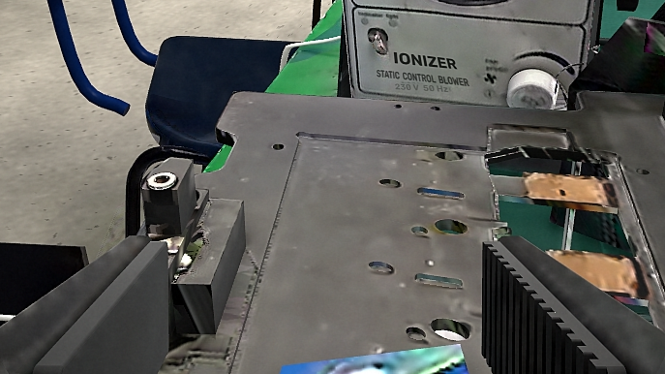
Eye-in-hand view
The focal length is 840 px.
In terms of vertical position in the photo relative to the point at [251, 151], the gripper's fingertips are further down.
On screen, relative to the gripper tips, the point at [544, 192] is higher.
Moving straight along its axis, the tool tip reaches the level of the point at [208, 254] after 6 cm.
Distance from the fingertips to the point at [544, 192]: 14 cm.
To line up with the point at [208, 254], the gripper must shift left.
